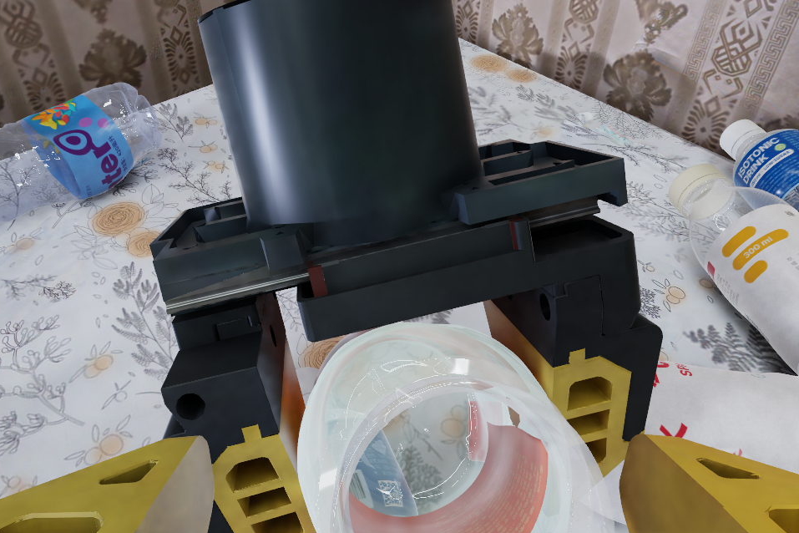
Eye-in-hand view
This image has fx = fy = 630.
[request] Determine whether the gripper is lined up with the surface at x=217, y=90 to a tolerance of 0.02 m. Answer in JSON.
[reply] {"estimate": false}
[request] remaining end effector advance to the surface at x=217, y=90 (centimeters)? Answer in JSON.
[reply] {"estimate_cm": 6.9}
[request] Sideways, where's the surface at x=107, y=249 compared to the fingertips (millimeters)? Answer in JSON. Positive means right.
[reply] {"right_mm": -198}
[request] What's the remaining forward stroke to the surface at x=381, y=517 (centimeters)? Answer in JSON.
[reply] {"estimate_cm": 7.4}
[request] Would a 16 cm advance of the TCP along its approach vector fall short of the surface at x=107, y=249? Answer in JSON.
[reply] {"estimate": true}
